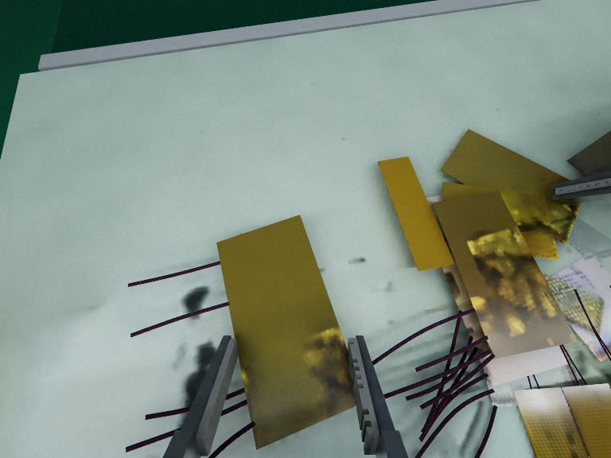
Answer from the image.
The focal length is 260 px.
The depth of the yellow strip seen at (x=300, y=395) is 121 mm.
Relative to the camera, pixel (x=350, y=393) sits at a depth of 121 mm.
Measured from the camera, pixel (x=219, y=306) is 137 mm away.
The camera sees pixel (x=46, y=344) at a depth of 165 mm.
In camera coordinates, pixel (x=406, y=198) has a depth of 185 mm.
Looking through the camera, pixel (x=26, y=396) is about 155 mm away.
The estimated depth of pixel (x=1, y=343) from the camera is 165 mm.
